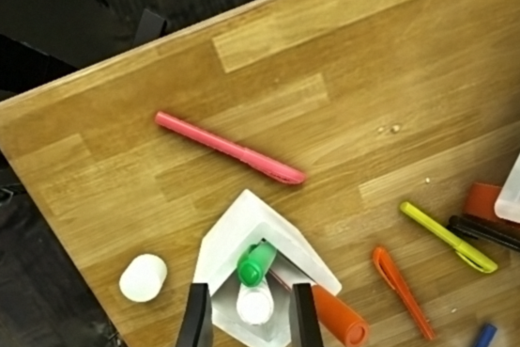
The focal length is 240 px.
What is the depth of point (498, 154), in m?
0.243
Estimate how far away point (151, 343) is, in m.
0.255
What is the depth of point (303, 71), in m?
0.207
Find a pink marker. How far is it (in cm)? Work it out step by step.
Pixel: (221, 146)
Opposite edges: (155, 116), (242, 153)
Apparent span = √((242 - 155)² + (153 - 116)²) = 95 px
True span ≈ 7.5 cm
Depth = focal length · true span / apparent span = 240 · 7.5 / 95 = 18.9 cm
